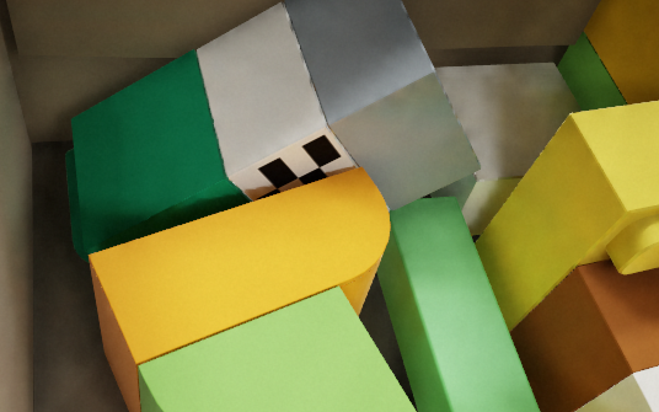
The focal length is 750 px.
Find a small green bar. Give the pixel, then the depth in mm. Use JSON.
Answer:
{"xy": [476, 389], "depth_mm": 126}

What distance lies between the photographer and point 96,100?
155 mm

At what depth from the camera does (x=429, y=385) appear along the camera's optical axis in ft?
0.431

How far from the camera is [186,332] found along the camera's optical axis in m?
0.104

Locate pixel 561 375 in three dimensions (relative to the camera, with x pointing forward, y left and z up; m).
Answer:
(0.131, -0.041, -0.030)

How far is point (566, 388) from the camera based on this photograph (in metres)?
0.131

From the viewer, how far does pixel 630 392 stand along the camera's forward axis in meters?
0.115

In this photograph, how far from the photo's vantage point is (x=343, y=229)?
0.395 feet

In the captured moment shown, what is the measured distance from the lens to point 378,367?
10.6 cm

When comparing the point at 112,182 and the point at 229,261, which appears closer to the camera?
the point at 229,261

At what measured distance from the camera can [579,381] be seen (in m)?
0.127

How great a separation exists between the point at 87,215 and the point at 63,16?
1.38 inches

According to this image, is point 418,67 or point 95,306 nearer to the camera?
point 418,67

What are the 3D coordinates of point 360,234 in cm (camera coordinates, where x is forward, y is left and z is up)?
(12.1, -0.5, -0.5)

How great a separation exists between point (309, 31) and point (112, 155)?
43 mm

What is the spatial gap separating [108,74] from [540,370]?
102mm
